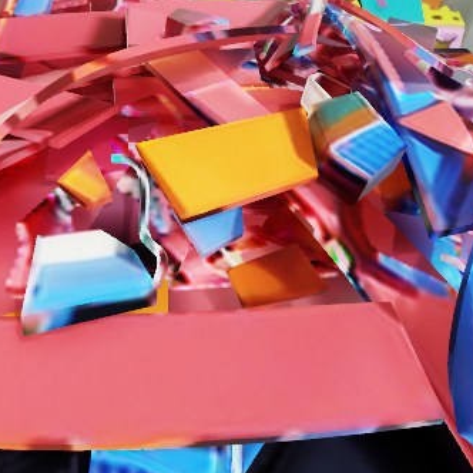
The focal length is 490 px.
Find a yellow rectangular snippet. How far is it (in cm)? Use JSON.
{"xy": [241, 158], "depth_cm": 12.9}
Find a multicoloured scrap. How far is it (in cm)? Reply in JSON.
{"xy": [354, 148], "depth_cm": 12.4}
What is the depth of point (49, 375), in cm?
8.6
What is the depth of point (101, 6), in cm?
21.6
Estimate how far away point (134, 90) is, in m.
0.162
